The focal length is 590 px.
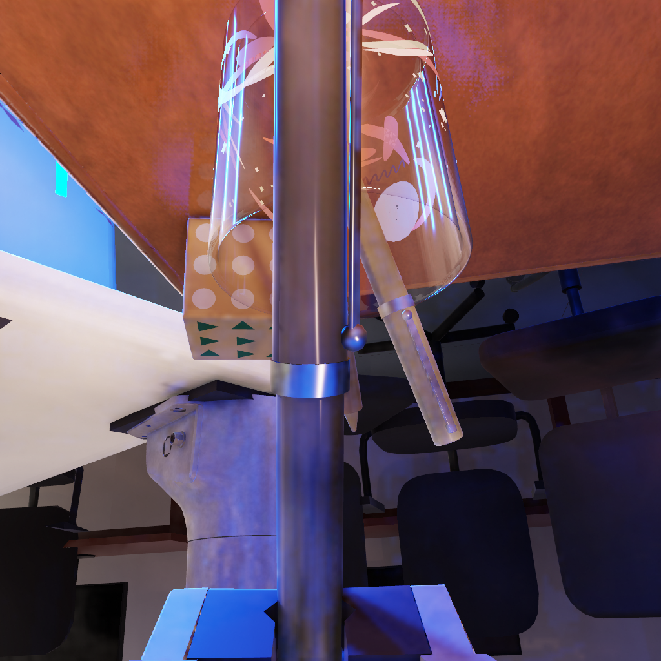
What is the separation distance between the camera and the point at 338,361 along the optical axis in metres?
0.073

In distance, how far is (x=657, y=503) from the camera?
1.486 m

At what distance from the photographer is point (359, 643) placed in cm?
6.9

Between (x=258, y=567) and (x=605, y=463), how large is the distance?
128.5cm

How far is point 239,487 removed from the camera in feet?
1.964

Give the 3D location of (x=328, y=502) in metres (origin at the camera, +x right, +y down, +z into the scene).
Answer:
(0.000, 0.021, 0.074)

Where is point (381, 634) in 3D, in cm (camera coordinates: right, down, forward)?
(0.6, 3.6, 7.0)

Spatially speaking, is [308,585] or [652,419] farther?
[652,419]

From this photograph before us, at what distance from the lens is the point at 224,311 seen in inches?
11.26

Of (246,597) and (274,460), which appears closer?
(246,597)

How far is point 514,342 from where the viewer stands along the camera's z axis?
1.351m

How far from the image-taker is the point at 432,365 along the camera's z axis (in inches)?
7.66

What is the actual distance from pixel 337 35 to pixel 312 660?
0.076m

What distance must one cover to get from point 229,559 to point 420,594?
0.539 m

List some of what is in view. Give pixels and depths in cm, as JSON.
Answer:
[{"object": "pen", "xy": [301, 290], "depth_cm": 7.0}]

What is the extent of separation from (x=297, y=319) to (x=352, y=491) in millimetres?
1919

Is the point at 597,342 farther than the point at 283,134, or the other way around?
the point at 597,342

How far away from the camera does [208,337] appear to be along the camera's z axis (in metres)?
0.306
